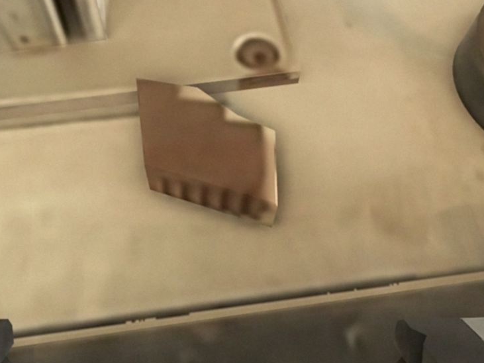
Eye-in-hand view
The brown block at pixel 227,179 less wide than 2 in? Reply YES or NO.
YES
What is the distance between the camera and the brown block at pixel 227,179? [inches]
around 5.3 in
